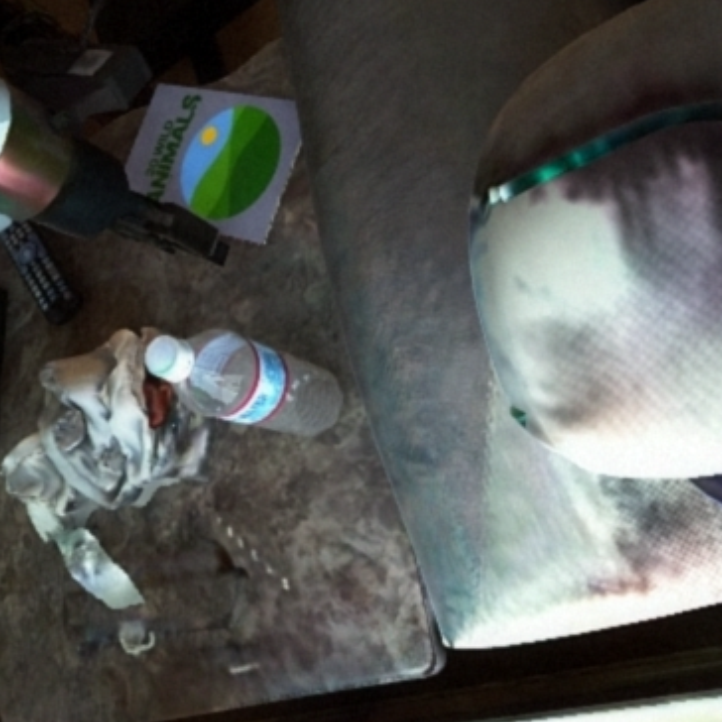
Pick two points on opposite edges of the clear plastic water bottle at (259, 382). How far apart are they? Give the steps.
Actual size: about 6.1 cm
Opposite edges: (244, 424), (273, 347)
Apparent size = sqrt((273 - 244)^2 + (424 - 347)^2) = 82 px
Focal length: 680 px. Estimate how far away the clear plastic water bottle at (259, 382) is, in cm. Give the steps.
Depth = focal length * actual size / apparent size = 680 * 6.1 / 82 = 50.6 cm
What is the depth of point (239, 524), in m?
0.62
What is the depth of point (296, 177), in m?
0.68
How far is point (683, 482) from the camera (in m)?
0.36
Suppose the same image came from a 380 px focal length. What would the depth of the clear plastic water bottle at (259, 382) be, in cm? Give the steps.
Depth = focal length * actual size / apparent size = 380 * 6.1 / 82 = 28.3 cm
